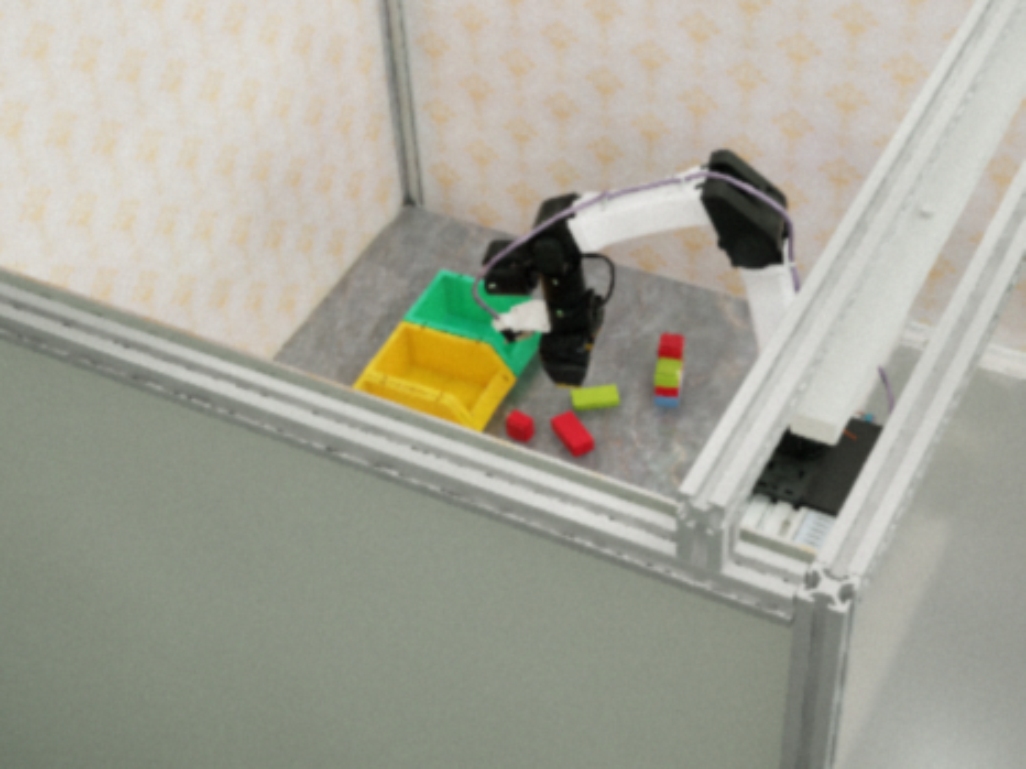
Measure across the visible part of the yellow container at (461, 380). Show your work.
Physical size ≈ 18.6 cm
Edge pixels: (387, 339), (503, 398)
Size in the image = √((503 − 387)² + (398 − 339)²) = 130 px
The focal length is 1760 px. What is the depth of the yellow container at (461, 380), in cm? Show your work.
Depth = focal length × physical size / size in the image = 1760 × 18.6 / 130 = 251.8 cm
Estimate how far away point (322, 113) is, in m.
2.604
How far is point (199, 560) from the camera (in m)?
1.487
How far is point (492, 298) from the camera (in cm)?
257.6
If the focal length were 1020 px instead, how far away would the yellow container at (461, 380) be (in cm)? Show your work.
Depth = focal length × physical size / size in the image = 1020 × 18.6 / 130 = 145.9 cm
